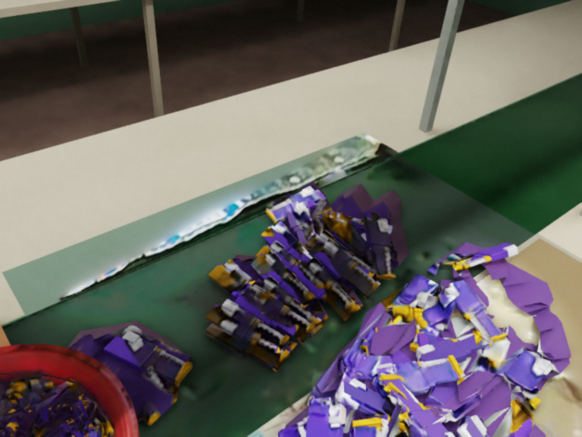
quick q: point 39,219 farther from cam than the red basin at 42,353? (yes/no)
Yes.
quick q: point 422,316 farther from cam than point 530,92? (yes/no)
No.
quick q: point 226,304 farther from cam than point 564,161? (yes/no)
No.
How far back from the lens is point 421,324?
85.2 centimeters.
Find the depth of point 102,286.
90.5 centimeters.
